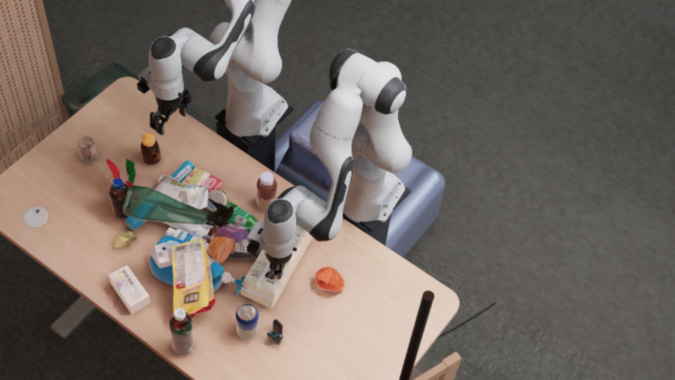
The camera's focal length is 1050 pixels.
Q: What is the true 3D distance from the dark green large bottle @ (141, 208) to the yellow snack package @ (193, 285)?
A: Approx. 1 foot
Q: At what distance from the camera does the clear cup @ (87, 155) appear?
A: Approx. 11 feet
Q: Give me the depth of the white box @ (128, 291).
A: Approx. 10 feet
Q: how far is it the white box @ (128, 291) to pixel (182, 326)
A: Approx. 1 foot
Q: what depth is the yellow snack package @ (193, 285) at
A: Approx. 10 feet
